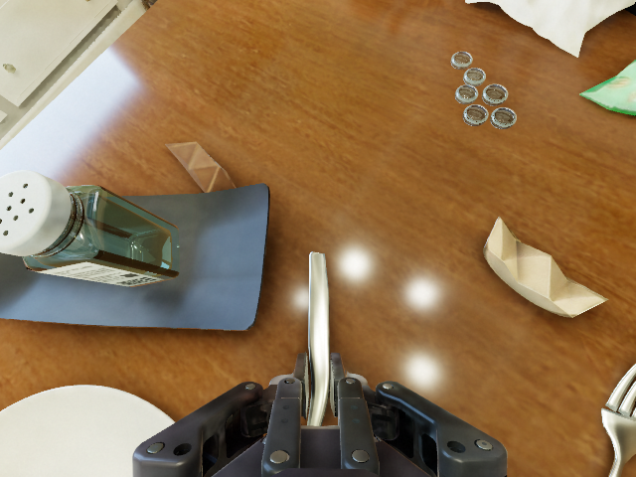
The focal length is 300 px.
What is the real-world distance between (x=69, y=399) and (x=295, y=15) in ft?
1.23

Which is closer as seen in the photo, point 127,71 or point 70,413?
point 70,413

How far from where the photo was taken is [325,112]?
0.27 m

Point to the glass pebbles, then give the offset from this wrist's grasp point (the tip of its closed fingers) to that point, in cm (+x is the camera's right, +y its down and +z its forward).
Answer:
(457, 60), offset (11.8, -23.7, 6.3)

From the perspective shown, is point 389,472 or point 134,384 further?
point 134,384

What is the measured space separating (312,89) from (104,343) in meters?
0.27

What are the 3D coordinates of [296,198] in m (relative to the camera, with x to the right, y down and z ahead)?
(-0.017, -0.033, 0.247)

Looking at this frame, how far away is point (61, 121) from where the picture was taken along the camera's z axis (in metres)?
0.30

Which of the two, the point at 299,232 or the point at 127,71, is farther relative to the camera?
the point at 127,71

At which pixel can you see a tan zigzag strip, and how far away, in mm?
(518, 269), 198 mm

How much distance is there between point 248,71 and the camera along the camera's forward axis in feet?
0.97

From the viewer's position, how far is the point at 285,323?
21.7cm

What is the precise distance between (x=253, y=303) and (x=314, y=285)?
0.04 m

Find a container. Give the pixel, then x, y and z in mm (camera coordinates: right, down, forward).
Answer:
(103, 243), at (-112, 3, 160)

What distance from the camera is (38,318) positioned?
0.22 meters

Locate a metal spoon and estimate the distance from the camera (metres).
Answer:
(320, 363), 0.193 metres

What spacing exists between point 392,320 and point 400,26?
27.2 cm

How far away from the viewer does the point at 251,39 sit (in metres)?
0.31

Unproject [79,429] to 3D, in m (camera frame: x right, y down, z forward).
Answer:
(-0.153, 0.123, 0.196)

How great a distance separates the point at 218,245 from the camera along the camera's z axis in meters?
0.22

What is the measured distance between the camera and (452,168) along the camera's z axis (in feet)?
0.78
